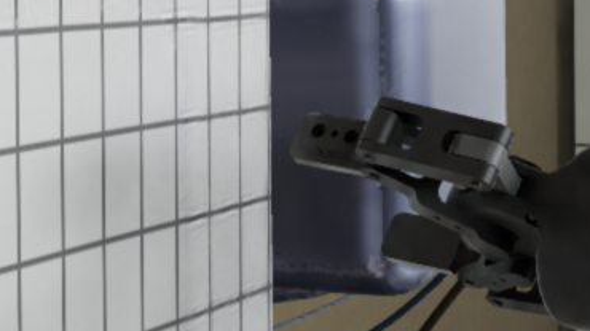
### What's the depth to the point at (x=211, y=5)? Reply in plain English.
From the viewpoint of this photo, the point at (x=211, y=5) is 1077 millimeters away.

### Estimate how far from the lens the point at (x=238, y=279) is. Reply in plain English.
Looking through the camera, the point at (x=238, y=279) is about 1121 millimeters away.

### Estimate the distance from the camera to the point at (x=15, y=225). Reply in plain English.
In this image, the depth of the point at (x=15, y=225) is roughly 903 millimeters.

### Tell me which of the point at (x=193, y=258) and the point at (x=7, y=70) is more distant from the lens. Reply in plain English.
Ranking the point at (x=193, y=258) and the point at (x=7, y=70) by depth, the farther comes out as the point at (x=193, y=258).

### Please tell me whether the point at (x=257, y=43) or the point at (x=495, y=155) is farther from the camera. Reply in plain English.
Of the two, the point at (x=257, y=43) and the point at (x=495, y=155), the farther is the point at (x=257, y=43).

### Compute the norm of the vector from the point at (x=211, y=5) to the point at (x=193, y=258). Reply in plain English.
The distance of the point at (x=211, y=5) from the point at (x=193, y=258) is about 123 millimeters.

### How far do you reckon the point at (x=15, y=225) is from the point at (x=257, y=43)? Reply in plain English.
The real-world distance between the point at (x=15, y=225) and the point at (x=257, y=43) is approximately 263 millimeters.

